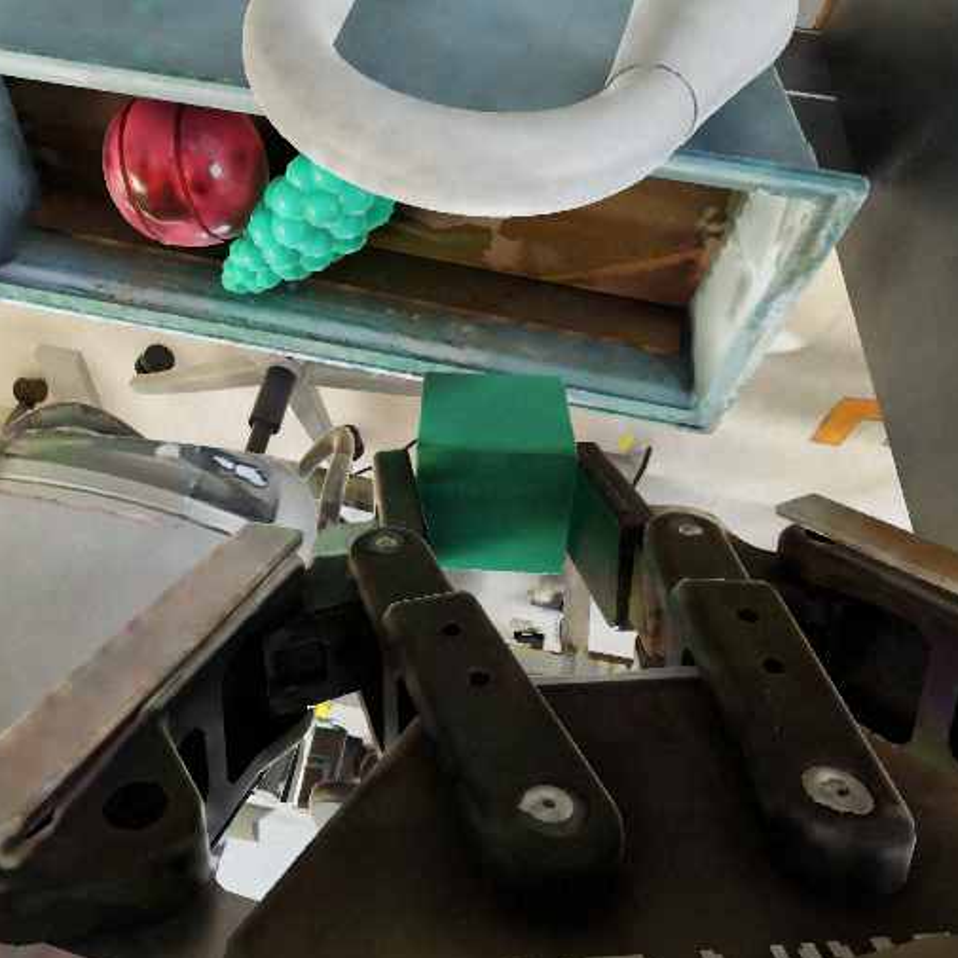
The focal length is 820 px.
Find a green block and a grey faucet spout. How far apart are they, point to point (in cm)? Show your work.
Green block: pixel (507, 463), depth ≈ 15.0 cm
Grey faucet spout: pixel (431, 152), depth ≈ 14.9 cm
Gap in the image plane ≈ 5.8 cm
Depth gap = 15.0 − 14.9 = 0.1 cm
Straight-line distance = √(gap in the image plane² + depth gap²) = √(5.8² + 0.1²) = 5.8 cm
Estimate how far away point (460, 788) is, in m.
0.077
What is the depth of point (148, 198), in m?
0.243
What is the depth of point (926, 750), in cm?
11.0
